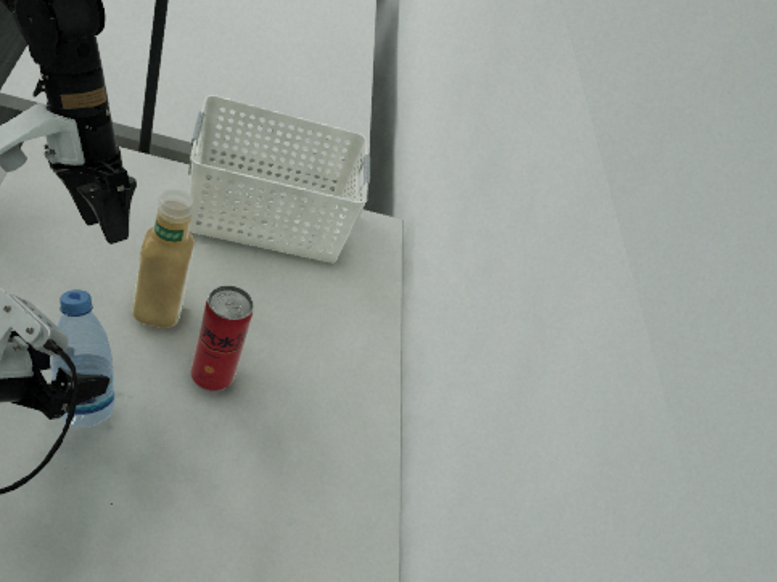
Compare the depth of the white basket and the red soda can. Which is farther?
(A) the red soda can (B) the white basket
(B)
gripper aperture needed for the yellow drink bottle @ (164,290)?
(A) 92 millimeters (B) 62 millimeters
(B)
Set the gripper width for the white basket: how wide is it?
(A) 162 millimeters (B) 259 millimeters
(B)
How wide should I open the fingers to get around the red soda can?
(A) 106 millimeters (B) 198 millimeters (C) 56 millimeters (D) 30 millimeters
(C)
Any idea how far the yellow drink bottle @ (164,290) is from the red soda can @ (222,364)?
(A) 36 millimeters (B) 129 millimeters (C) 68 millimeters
(B)
